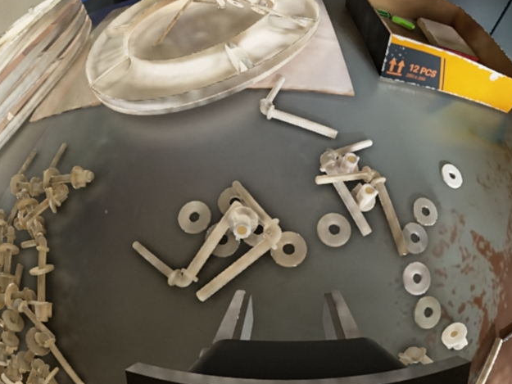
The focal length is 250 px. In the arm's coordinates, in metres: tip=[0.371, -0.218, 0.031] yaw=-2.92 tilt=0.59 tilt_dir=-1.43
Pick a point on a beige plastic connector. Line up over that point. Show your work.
Beige plastic connector: pixel (30, 295)
Going straight down, the gripper lands at: (282, 307)
Error right in the image ~ -0.257 m
Error up in the image ~ -0.022 m (measured parallel to the ground, though from here the point appears above the landing spot)
Image right, in the arm's axes = (cos(yaw), sin(yaw)) = (cos(-2.92), sin(-2.92)) = (-0.976, -0.220)
Image up, in the arm's axes = (-sin(yaw), cos(yaw)) = (0.220, -0.976)
Move = error right * image right + error up * image up = -0.257 * (-0.976, -0.220) + (-0.022) * (0.220, -0.976) = (0.246, 0.078) m
Target = tip + move = (0.371, -0.218) + (0.246, 0.078) = (0.617, -0.140) m
Distance to move = sqrt(0.246**2 + 0.078**2) = 0.258 m
Lined up to begin with (within 0.02 m)? 0.258 >= 0.02, so no
